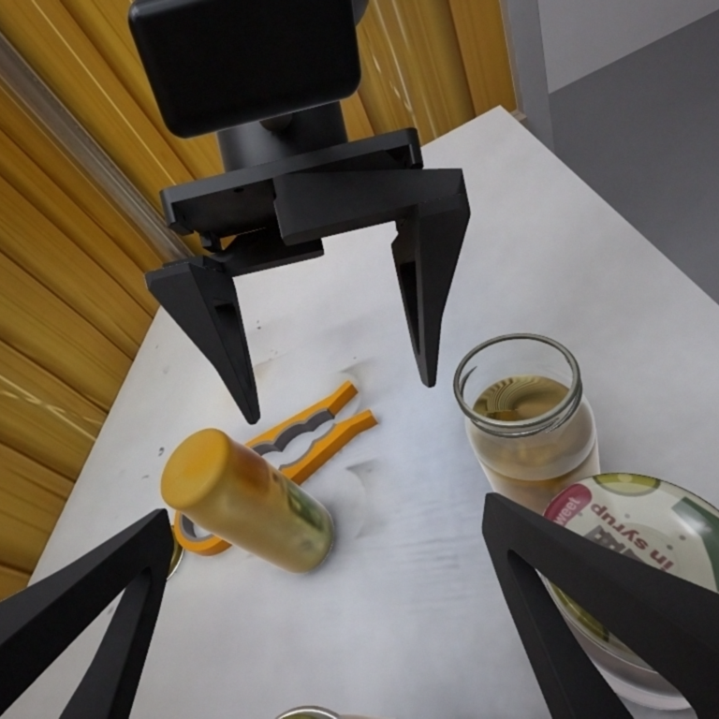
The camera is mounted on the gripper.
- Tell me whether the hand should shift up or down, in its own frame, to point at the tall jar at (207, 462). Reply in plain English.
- In the gripper's own frame, the vertical direction toward the tall jar at (207, 462) is down.
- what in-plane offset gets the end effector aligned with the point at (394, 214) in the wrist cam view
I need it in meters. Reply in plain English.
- Roughly 0.028 m to the right and 0.081 m up.
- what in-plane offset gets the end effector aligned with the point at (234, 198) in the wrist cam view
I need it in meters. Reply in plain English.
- Roughly 0.035 m to the left and 0.088 m up.
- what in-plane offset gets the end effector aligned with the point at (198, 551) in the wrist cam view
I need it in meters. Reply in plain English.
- Roughly 0.108 m to the left and 0.203 m down.
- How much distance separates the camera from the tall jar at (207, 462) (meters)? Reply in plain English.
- 0.231 m from the camera.
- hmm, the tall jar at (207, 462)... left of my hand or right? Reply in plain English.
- From what I can see, left.
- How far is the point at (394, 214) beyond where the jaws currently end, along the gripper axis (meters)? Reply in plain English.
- Something like 0.074 m.
